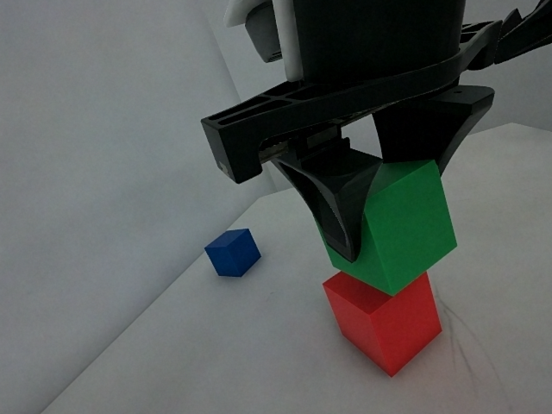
Prompt: Which one is closer to the lens, point (x=231, y=91) or point (x=57, y=235), in this image?
a) point (x=231, y=91)
b) point (x=57, y=235)
Response: b) point (x=57, y=235)

Prompt: Which one is closer to the lens, the blue cube @ (x=241, y=243) or point (x=424, y=241), in this image?
a) the blue cube @ (x=241, y=243)
b) point (x=424, y=241)
Response: b) point (x=424, y=241)

Prompt: Which one is closer to the lens, point (x=102, y=256) or point (x=510, y=227), in this image?
a) point (x=510, y=227)
b) point (x=102, y=256)
Response: a) point (x=510, y=227)

Prompt: Which one is closer to the lens, point (x=543, y=356) or point (x=47, y=407), in this image?
a) point (x=543, y=356)
b) point (x=47, y=407)
Response: a) point (x=543, y=356)

